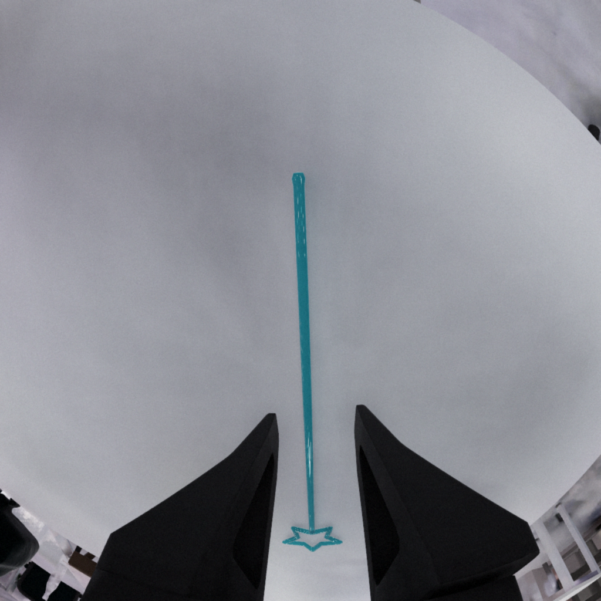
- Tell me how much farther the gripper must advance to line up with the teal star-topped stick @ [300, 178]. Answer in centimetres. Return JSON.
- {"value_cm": 2.2}
